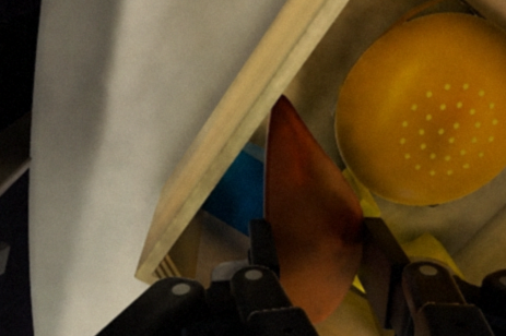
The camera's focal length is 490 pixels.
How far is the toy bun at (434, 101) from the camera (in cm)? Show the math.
Physical size ≈ 6.7 cm
Endpoints: (434, 14), (434, 204)
Size in the image = 204 - 14 = 190 px
Distance from the camera = focal length × physical size / size in the image = 490 × 6.7 / 190 = 17.3 cm
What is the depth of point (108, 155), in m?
0.201
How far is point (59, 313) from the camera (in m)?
0.240
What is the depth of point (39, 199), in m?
0.210
